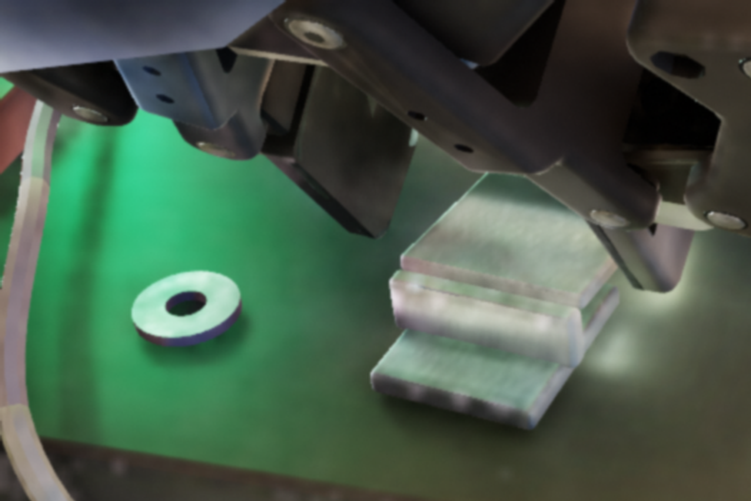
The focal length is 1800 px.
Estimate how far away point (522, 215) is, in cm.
29.3
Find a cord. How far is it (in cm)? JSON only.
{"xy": [50, 491], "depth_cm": 26.6}
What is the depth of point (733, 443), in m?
0.27
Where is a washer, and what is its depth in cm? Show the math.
Pixel: (160, 321)
Opposite edges: (133, 322), (240, 295)
Apparent size = sqrt((240 - 133)^2 + (322 - 295)^2) = 110 px
Actual size: about 1.8 cm
Distance = focal length * actual size / apparent size = 1800 * 1.8 / 110 = 29.5 cm
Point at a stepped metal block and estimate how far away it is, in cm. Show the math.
Pixel: (521, 261)
Opposite edges: (404, 253), (575, 367)
Apparent size = sqrt((575 - 404)^2 + (367 - 253)^2) = 206 px
Actual size: about 3.3 cm
Distance = focal length * actual size / apparent size = 1800 * 3.3 / 206 = 28.8 cm
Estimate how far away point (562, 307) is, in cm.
27.2
